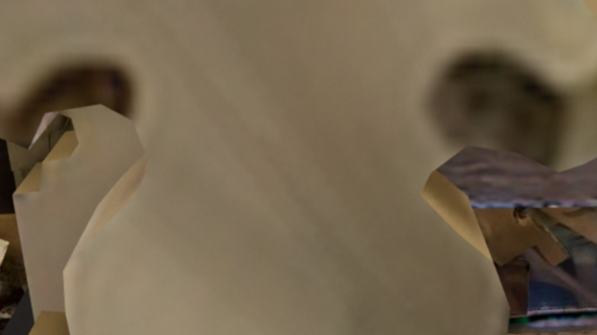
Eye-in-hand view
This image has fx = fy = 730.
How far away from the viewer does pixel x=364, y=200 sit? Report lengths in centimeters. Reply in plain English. The depth at pixel x=364, y=200 is 7.2 centimetres.
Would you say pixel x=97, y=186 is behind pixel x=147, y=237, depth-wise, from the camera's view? Yes.
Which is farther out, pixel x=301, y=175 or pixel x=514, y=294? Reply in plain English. Depth comparison of pixel x=301, y=175 and pixel x=514, y=294: the farther is pixel x=514, y=294.
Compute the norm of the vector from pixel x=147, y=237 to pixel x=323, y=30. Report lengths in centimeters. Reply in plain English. The real-world distance between pixel x=147, y=237 and pixel x=323, y=30 is approximately 2.8 centimetres.
